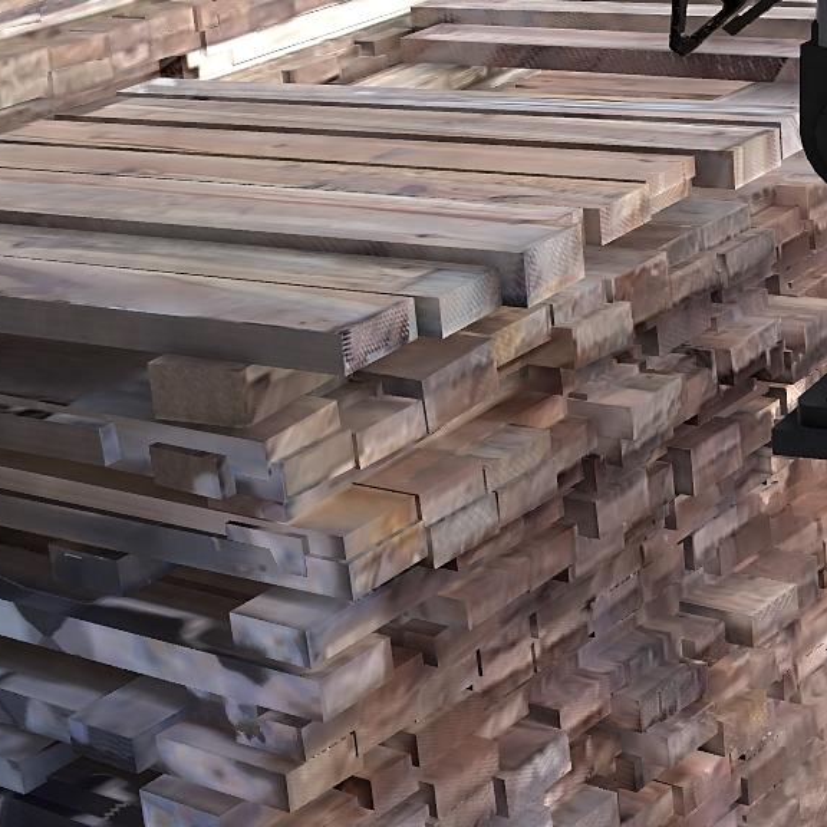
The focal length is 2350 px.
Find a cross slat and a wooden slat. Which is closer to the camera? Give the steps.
Cross slat: at (210, 402), depth ≈ 110.9 cm
Wooden slat: at (620, 52), depth ≈ 166.2 cm
Compare the depths: 110.9 < 166.2
Closer to the camera: cross slat
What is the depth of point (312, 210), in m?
1.254
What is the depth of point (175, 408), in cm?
112.2
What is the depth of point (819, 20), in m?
1.024
